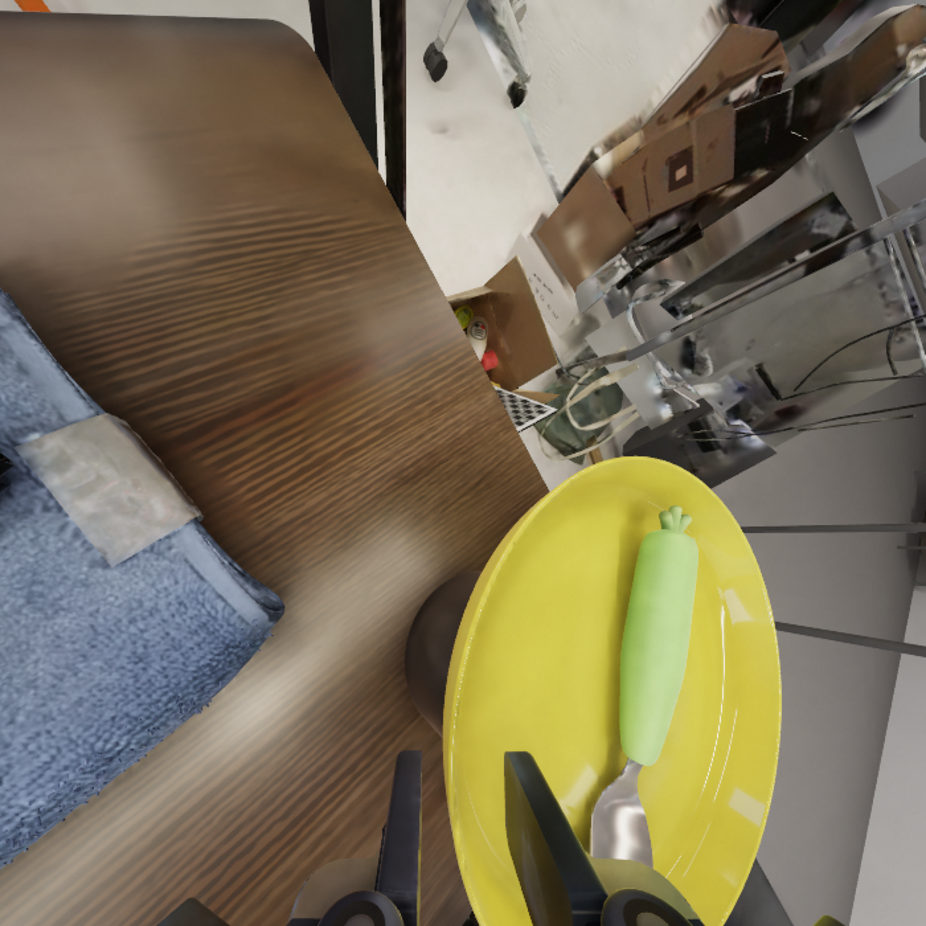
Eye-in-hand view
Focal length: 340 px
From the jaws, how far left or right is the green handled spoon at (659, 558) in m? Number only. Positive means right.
+0.083
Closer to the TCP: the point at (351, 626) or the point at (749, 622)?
point at (351, 626)
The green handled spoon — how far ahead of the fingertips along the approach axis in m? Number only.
0.044
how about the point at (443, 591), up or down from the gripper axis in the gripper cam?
up
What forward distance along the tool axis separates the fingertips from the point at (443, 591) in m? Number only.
0.090
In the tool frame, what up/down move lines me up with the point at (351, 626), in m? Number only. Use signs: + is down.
-0.021
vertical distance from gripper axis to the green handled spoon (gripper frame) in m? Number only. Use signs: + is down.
-0.056
